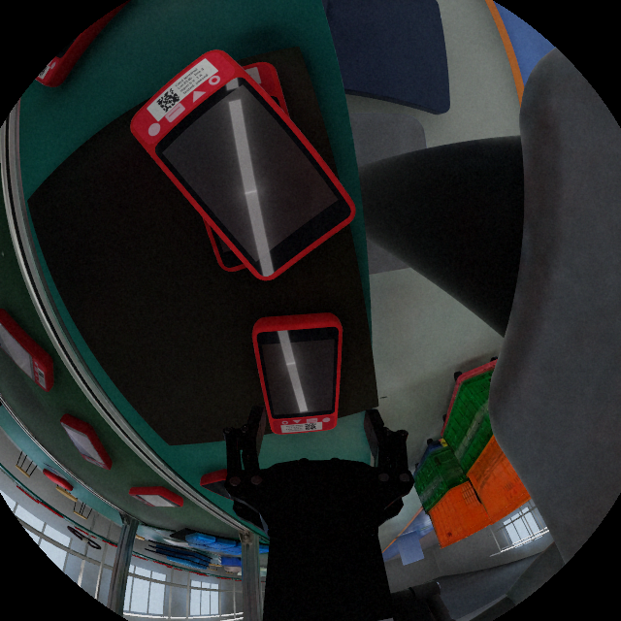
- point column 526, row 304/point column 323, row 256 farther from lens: point column 323, row 256
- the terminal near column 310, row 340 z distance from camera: 0.17 meters
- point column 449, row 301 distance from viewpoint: 1.09 meters
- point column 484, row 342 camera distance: 1.25 meters
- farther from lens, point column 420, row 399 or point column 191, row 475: point column 420, row 399
